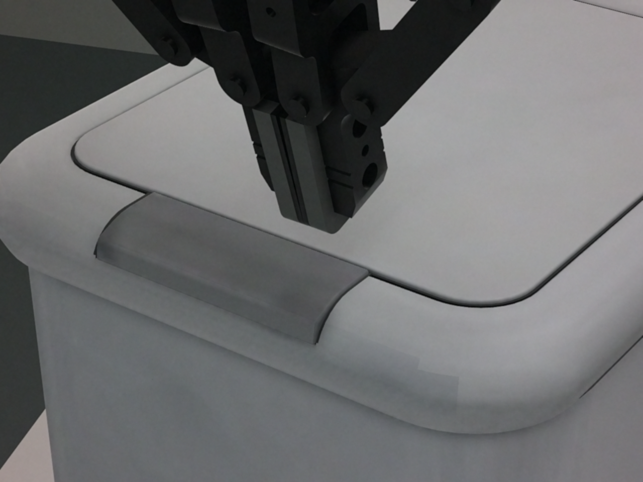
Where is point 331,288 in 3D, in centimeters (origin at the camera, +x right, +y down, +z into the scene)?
(0.2, 1.2, 45.0)

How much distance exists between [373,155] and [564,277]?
7.6cm

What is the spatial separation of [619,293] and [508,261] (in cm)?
3.0

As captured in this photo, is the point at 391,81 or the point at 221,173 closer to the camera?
the point at 391,81

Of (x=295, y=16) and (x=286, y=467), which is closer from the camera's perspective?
(x=295, y=16)

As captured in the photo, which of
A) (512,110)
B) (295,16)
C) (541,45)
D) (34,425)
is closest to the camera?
(295,16)

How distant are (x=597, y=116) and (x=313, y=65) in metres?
0.19

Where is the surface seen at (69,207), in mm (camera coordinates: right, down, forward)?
(-70, -9, 490)

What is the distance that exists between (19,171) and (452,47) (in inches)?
7.81

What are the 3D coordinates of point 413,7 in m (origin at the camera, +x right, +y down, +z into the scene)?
(0.018, -0.045, 0.343)

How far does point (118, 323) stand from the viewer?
0.50 m

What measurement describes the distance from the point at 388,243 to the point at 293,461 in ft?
0.22

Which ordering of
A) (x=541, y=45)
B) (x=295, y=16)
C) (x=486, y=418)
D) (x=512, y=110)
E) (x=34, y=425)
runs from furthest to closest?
(x=34, y=425) > (x=541, y=45) > (x=512, y=110) > (x=486, y=418) > (x=295, y=16)

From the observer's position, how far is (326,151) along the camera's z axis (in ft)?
1.31

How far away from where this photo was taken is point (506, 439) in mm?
448

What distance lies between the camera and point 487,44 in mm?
585

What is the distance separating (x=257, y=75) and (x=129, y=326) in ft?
0.44

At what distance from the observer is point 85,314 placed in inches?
20.12

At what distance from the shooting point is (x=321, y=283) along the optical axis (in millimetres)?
452

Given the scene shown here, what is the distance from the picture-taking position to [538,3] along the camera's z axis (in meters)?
0.62

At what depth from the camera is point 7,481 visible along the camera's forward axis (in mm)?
921

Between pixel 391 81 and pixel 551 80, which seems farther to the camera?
pixel 551 80

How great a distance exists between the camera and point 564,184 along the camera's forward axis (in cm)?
50.0
